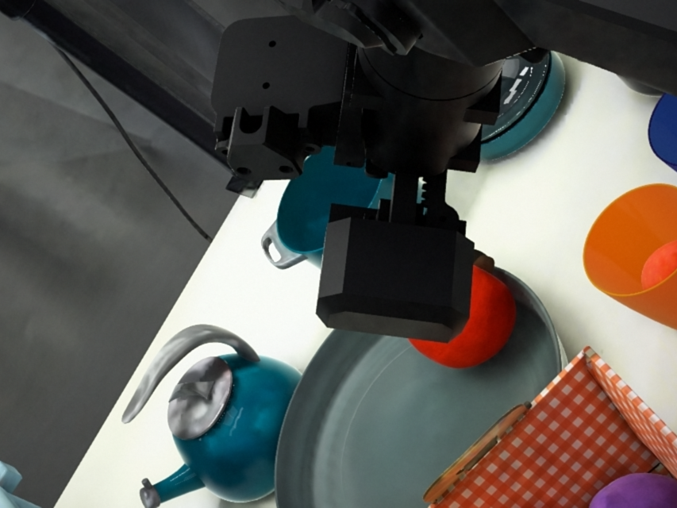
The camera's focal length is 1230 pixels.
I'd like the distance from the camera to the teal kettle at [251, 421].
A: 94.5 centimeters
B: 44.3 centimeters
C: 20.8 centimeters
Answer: A
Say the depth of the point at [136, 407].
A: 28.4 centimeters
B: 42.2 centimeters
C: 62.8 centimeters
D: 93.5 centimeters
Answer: D
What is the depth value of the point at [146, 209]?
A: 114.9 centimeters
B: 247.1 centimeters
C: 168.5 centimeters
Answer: C
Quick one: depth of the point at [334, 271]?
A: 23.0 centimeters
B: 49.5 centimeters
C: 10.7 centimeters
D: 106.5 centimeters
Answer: B
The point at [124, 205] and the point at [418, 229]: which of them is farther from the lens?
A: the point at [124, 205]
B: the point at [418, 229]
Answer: A
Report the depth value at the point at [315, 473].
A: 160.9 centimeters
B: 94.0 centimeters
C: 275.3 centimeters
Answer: B
